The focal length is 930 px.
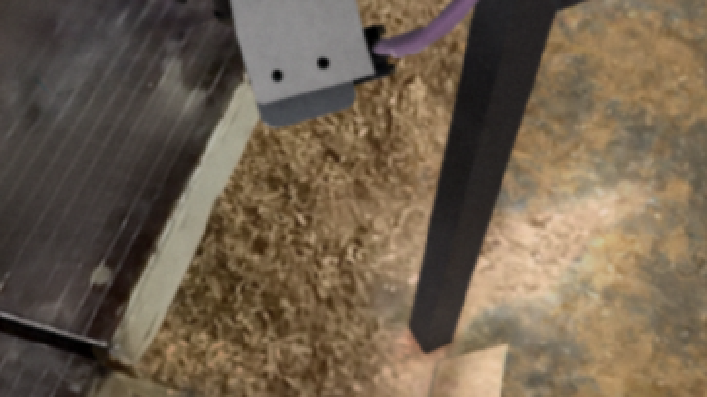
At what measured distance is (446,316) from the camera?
4.830ft

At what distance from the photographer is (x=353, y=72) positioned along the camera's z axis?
0.399 metres

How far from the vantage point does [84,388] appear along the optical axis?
0.573m

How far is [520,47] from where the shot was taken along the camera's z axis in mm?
902

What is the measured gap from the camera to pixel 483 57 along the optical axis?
0.934 metres

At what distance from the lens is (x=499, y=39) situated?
34.95 inches

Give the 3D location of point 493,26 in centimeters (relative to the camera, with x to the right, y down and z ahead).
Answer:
(13.6, -16.6, 88.8)

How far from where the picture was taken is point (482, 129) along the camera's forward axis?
3.299 feet

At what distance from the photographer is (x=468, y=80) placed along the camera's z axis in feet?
3.247

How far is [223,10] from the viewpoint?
424 millimetres
